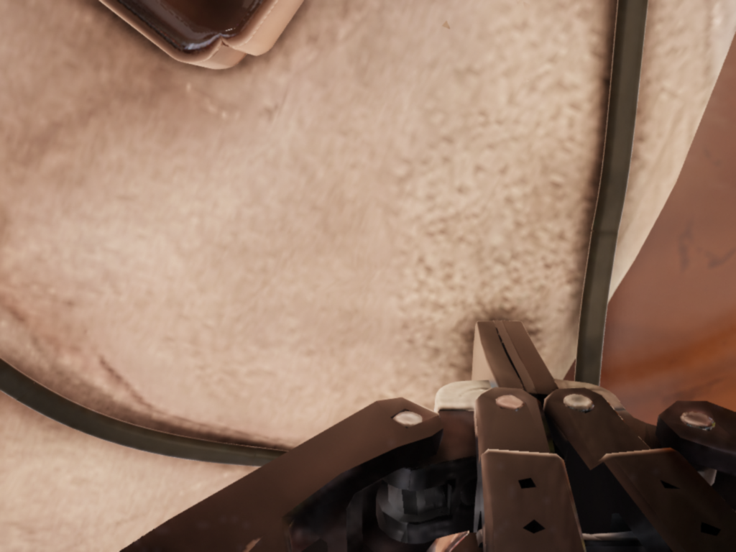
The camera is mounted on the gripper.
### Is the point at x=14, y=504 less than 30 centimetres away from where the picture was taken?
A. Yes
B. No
A

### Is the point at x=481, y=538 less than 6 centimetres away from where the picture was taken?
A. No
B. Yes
A

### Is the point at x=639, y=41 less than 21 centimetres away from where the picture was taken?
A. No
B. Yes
B

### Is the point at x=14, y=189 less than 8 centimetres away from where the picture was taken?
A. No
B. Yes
A

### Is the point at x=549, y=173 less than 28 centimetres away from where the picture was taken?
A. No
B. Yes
B

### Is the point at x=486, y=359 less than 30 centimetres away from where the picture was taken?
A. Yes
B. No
A

